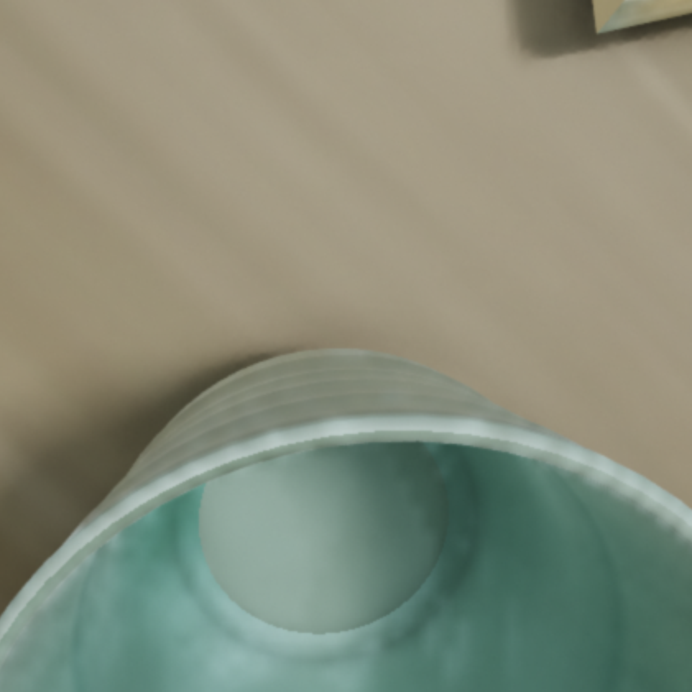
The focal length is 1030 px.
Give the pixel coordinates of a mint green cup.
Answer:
[419, 655]

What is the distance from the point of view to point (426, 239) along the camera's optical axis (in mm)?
194

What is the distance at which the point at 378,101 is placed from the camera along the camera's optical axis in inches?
7.51

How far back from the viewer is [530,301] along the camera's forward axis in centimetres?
19.7

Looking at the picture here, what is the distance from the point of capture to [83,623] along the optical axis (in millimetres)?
135

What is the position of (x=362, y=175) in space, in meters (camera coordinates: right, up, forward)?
(0.003, 0.030, 0.192)

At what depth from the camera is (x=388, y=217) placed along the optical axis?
193mm

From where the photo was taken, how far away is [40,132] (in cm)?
18.7

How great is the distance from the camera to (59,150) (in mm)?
188

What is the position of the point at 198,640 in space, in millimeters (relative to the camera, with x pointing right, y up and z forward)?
(-28, -55, 188)

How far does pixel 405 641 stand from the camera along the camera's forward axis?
19.6cm

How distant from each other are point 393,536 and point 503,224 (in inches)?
2.44
